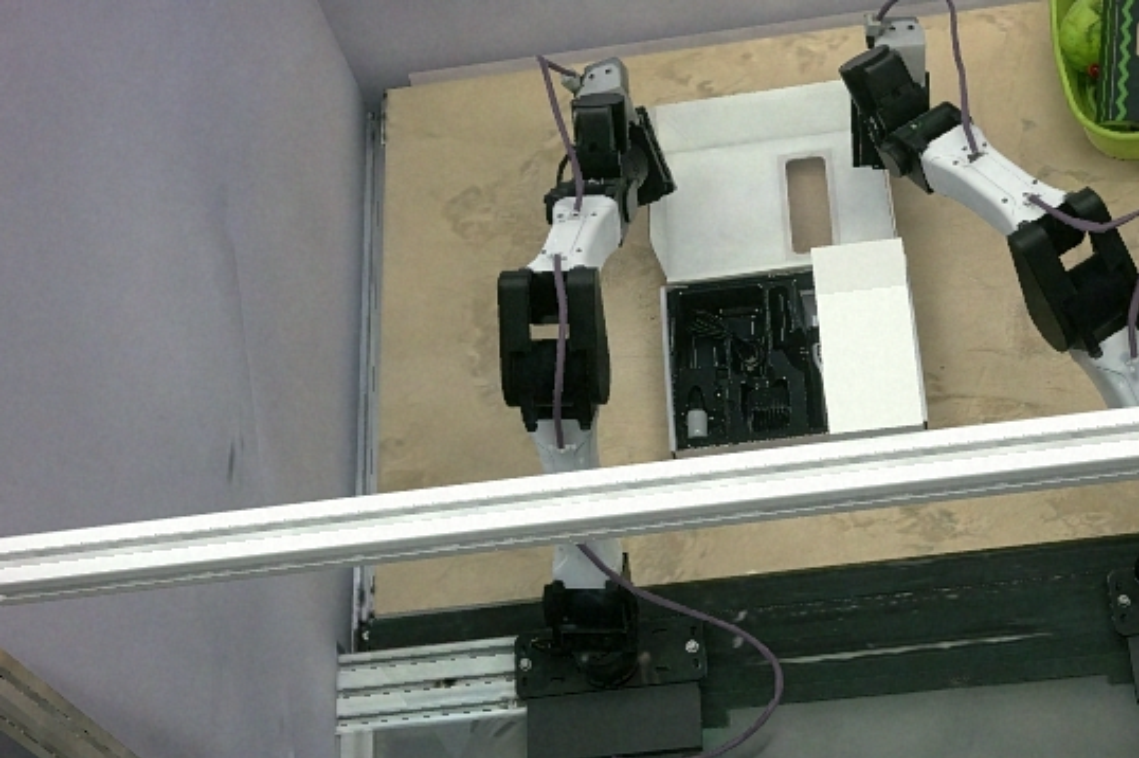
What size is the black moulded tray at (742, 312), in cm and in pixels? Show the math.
Physical size ≈ 15.1 cm
Opposite edges: (671, 368), (808, 354)
Size in pixels = √((808 - 671)² + (368 - 354)²) = 138 px
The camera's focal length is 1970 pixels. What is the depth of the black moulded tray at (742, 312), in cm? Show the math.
Distance = focal length × physical size / size in pixels = 1970 × 15.1 / 138 = 215.6 cm
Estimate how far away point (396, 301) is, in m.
2.312
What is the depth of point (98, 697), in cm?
148.3
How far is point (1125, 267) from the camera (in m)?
1.799
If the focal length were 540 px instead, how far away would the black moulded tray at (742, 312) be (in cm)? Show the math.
Distance = focal length × physical size / size in pixels = 540 × 15.1 / 138 = 59.1 cm
